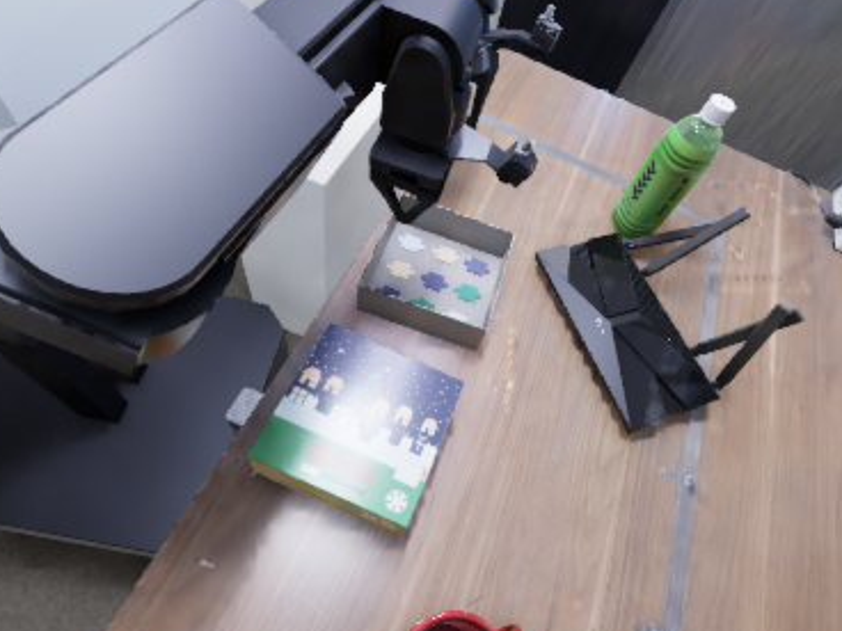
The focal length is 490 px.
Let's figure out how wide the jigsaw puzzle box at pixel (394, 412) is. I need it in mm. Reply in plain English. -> 154 mm
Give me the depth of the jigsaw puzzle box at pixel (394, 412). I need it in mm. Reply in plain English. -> Roughly 481 mm from the viewpoint.
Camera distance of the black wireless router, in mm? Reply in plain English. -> 649 mm or so.
